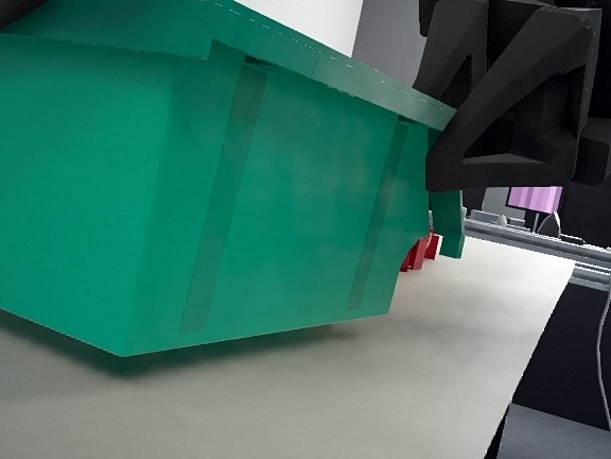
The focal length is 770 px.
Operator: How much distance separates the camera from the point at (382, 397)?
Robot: I'd estimate 0.205 m.
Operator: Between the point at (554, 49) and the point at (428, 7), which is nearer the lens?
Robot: The point at (554, 49) sits closer.
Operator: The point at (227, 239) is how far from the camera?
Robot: 0.186 m or so.
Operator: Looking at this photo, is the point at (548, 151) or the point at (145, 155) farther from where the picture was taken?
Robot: Looks like the point at (548, 151).
